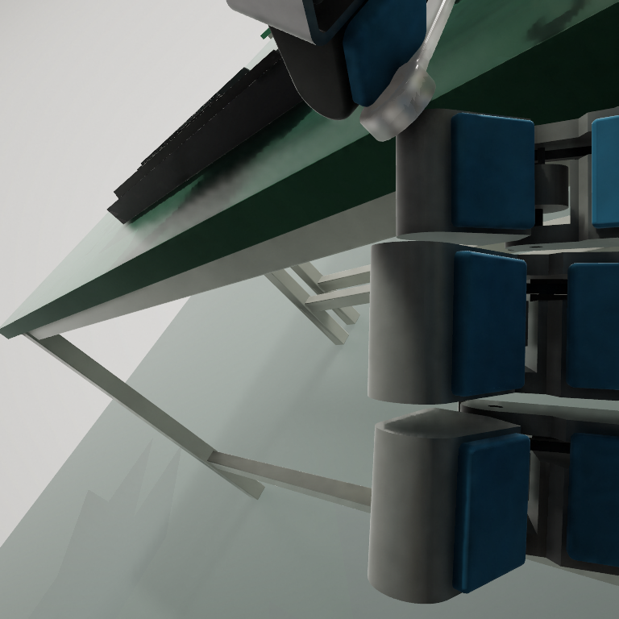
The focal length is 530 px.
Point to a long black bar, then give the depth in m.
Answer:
(242, 117), 0.436 m

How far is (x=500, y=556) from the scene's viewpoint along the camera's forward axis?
84 mm

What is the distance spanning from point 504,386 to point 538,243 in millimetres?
46

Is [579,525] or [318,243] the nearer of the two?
[579,525]

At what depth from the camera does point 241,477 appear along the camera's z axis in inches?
54.20

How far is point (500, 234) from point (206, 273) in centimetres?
37.7

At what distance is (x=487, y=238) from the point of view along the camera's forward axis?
0.12m

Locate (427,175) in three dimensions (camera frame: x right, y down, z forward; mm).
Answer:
(23, -26, 104)

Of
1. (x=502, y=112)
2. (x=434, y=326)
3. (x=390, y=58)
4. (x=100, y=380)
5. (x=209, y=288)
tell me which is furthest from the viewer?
(x=100, y=380)

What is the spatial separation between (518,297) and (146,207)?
628mm

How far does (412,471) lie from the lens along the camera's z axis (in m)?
0.08

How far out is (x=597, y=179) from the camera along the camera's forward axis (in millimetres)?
107

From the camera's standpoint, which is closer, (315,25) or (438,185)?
(315,25)

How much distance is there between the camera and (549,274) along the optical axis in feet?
0.32

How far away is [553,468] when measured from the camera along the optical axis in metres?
0.10

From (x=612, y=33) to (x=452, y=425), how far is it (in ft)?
0.42

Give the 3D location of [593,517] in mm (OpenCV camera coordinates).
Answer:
(49, 36, 92)

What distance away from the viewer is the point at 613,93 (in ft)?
0.53
